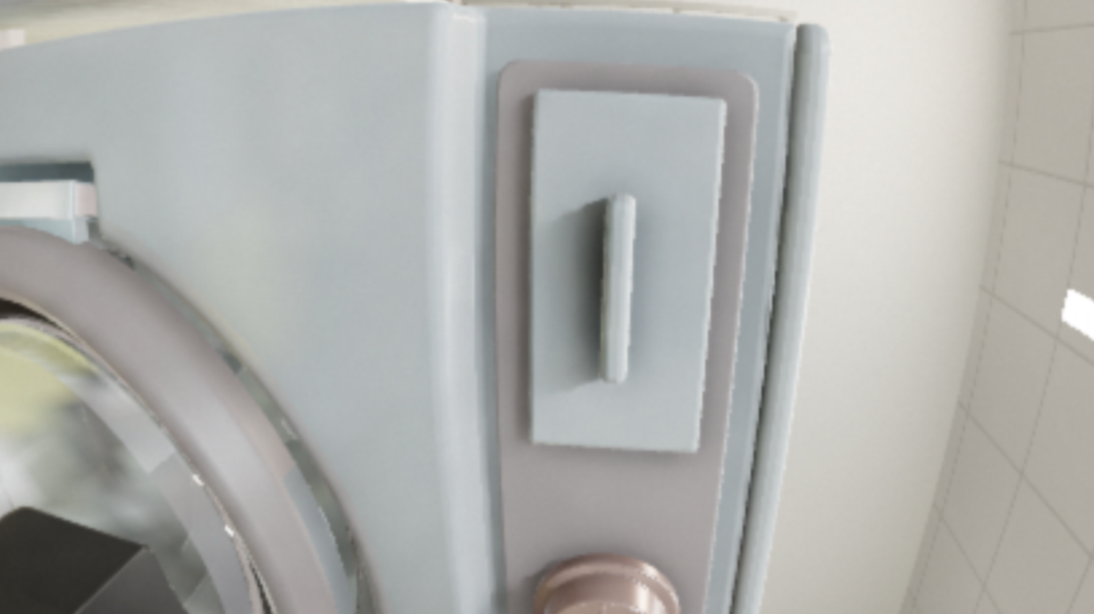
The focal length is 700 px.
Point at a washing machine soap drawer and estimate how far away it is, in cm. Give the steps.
Position in the image: (650, 328)
Opposite edges: (610, 447), (630, 94)
Apparent size = √((630 - 610)² + (447 - 94)²) = 354 px
Actual size ≈ 9.9 cm
Distance from the camera = focal length · actual size / apparent size = 700 · 9.9 / 354 = 19.6 cm
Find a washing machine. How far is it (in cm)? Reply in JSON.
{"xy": [320, 250], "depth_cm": 17.3}
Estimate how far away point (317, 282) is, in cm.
17.6
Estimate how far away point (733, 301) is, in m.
0.192
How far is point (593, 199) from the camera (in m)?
0.180
